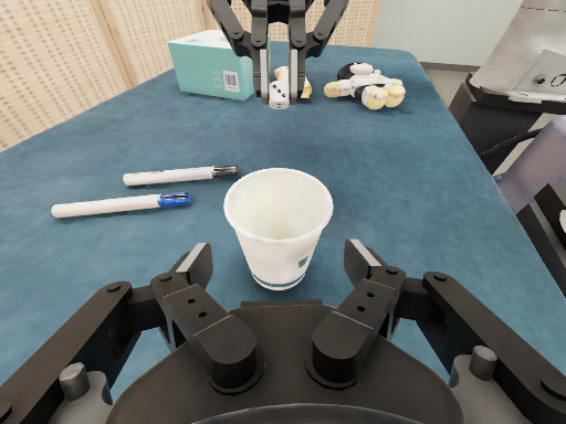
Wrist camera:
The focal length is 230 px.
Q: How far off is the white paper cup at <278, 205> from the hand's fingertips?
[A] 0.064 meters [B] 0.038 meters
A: A
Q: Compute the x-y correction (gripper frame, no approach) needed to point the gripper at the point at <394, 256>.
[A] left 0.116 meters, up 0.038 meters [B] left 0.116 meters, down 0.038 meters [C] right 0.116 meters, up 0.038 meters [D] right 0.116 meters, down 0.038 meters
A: D
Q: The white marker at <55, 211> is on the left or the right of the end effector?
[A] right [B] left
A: B
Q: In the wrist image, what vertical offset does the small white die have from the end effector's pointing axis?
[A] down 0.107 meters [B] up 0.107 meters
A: B
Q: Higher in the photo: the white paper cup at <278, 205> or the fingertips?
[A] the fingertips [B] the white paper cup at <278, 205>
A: B
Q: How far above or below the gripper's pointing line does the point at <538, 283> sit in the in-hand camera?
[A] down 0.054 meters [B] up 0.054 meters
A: A
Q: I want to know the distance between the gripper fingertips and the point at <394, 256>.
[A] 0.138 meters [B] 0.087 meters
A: A
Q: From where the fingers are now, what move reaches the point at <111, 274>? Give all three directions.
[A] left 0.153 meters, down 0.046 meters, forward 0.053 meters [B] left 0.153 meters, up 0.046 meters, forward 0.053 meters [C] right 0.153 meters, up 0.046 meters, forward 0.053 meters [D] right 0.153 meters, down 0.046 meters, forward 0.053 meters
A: A
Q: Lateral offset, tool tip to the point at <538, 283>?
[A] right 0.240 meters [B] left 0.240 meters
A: A
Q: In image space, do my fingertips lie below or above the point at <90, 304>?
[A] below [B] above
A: B
